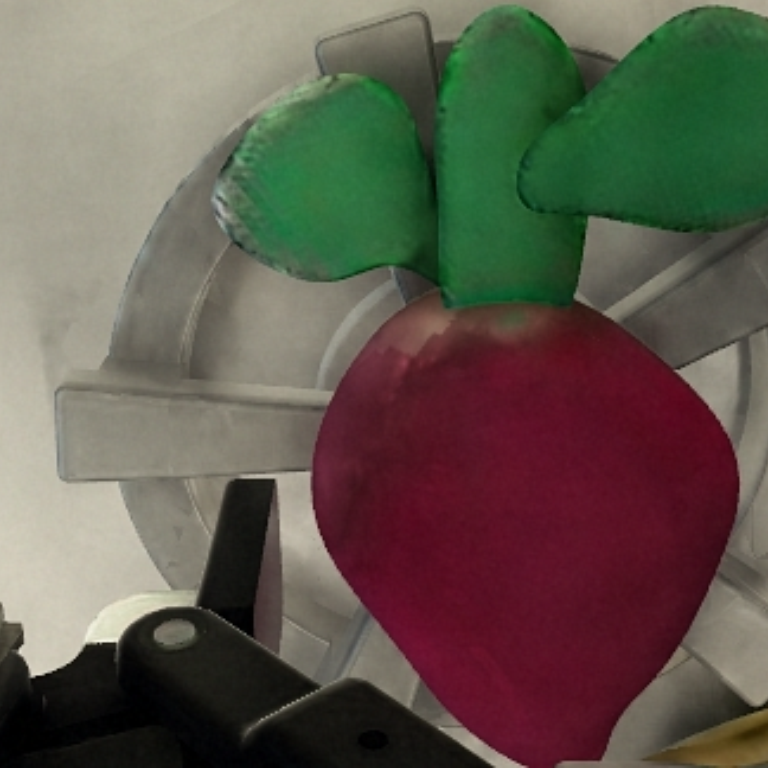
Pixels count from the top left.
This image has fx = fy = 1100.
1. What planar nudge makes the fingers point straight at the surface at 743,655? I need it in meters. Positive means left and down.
-0.036, 0.037
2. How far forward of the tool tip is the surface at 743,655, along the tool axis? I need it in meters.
0.013
